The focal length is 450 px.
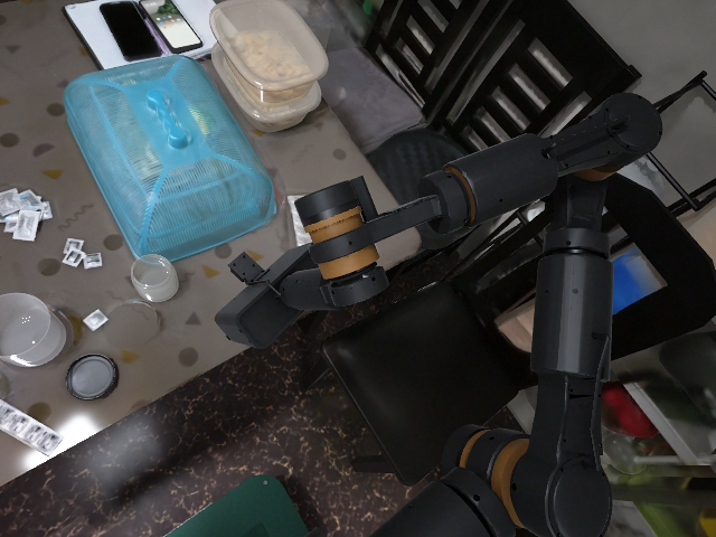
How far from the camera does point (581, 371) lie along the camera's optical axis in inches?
16.40

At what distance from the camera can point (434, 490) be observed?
1.464 feet

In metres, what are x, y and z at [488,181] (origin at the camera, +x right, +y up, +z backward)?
(0.110, 0.073, -0.377)

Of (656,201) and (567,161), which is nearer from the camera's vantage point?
(567,161)

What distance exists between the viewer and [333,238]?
0.351 metres

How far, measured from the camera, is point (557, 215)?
19.40 inches

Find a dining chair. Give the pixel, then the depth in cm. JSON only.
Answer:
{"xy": [570, 43], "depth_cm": 112.6}

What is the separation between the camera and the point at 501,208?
0.393 meters

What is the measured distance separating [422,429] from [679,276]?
2.118 feet

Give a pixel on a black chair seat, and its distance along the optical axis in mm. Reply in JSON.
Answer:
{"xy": [389, 369], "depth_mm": 1139}

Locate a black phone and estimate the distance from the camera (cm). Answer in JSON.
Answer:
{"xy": [142, 43], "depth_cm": 97.4}

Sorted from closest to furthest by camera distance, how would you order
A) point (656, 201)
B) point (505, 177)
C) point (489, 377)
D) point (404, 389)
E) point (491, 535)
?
point (505, 177) < point (491, 535) < point (656, 201) < point (404, 389) < point (489, 377)

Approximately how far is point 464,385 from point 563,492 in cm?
79.4

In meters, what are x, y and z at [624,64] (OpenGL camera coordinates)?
(0.634, 0.486, -1.065)

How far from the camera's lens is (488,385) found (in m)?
1.191

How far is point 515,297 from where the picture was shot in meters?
1.092

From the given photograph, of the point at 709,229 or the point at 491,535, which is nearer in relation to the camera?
the point at 491,535

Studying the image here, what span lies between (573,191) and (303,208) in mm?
307

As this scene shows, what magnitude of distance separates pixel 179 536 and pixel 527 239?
1.087 metres

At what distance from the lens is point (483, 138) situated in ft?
4.691
